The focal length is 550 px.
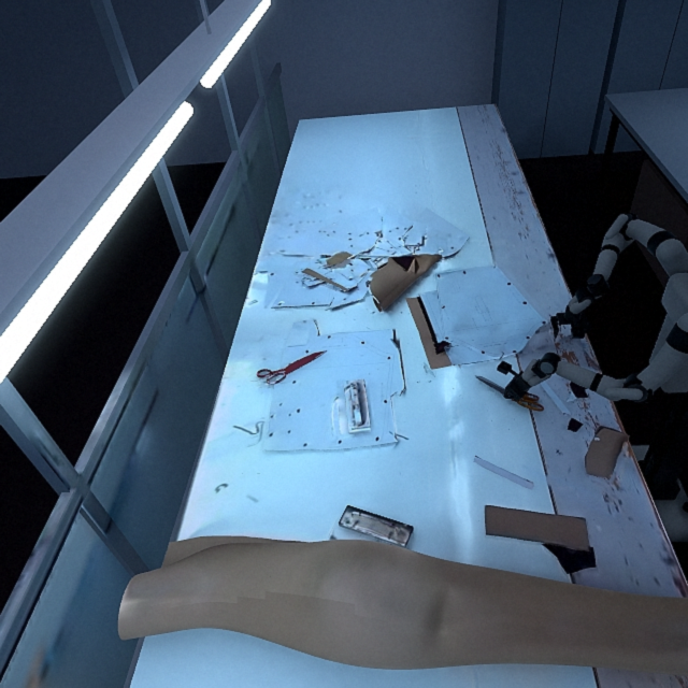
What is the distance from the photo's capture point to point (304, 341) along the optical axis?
2472mm

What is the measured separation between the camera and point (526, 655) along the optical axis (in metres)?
1.348

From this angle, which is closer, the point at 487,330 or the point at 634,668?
the point at 634,668

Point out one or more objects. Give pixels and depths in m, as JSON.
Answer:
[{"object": "pale blue pattern sheet", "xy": [453, 313], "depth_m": 2.515}, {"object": "small brown strip", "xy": [517, 525], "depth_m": 1.729}, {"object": "large brown roll", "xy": [252, 587], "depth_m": 1.492}, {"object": "weight", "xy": [389, 532], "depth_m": 1.736}]

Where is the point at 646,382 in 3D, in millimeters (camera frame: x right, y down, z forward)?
(950, 120, 1726)

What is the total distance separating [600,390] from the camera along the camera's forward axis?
1.818 m

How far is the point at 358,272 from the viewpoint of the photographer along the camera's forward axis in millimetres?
2796

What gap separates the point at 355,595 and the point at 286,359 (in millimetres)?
1182

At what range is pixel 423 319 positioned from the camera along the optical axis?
2506 mm

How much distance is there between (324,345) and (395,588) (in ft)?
3.993

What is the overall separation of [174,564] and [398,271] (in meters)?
1.676

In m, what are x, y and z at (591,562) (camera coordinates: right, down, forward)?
(0.730, 0.645, 1.620)

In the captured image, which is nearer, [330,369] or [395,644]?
[395,644]

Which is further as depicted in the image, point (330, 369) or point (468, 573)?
point (330, 369)

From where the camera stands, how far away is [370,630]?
1.349 metres

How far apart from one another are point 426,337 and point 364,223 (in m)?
0.978

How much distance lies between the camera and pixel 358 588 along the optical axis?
1410mm

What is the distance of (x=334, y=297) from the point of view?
2.672 meters
